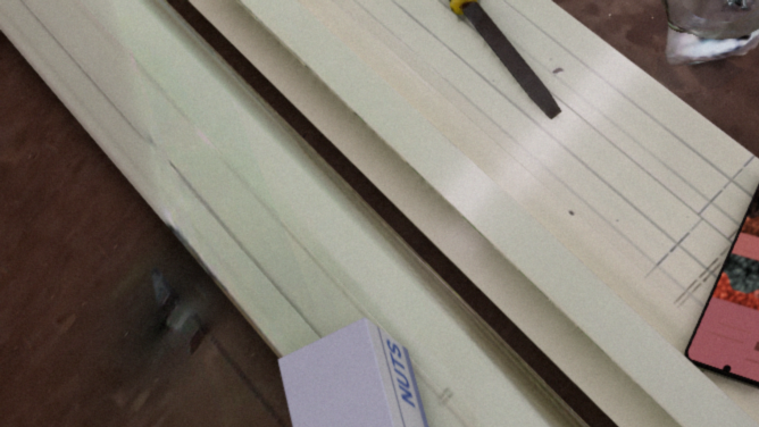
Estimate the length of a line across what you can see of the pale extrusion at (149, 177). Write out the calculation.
True span ≈ 4.0 cm
Opposite edges: (136, 189), (166, 163)
Apparent span = √((166 − 136)² + (189 − 163)²) = 40 px
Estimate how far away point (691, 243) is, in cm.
125.4
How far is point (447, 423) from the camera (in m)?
1.286
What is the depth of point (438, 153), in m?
1.320
